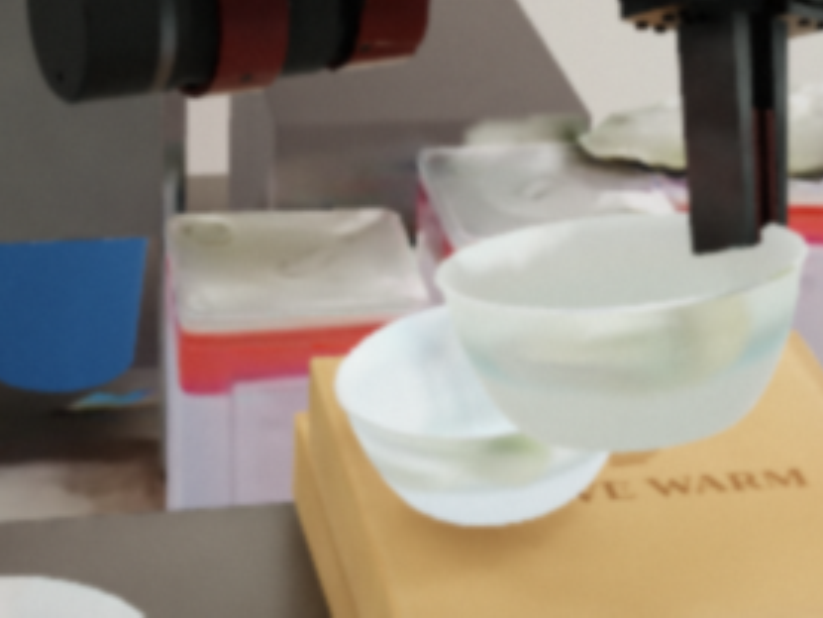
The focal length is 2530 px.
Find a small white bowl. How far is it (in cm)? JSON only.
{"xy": [586, 319], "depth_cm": 68.6}
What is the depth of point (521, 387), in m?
0.706
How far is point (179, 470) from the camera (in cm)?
238.4
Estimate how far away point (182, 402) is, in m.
2.344
